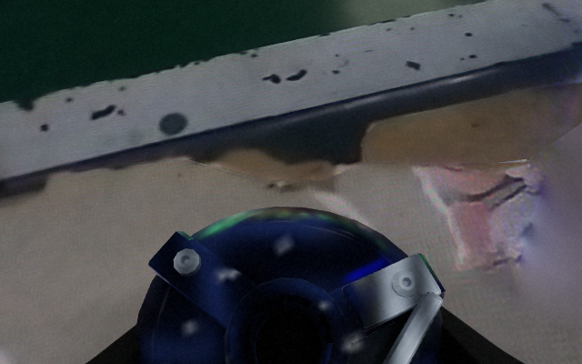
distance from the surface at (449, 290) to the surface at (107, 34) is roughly 23.4 centimeters
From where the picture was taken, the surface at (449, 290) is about 16.9 centimeters away.
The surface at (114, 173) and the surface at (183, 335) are 14.0 centimeters apart.
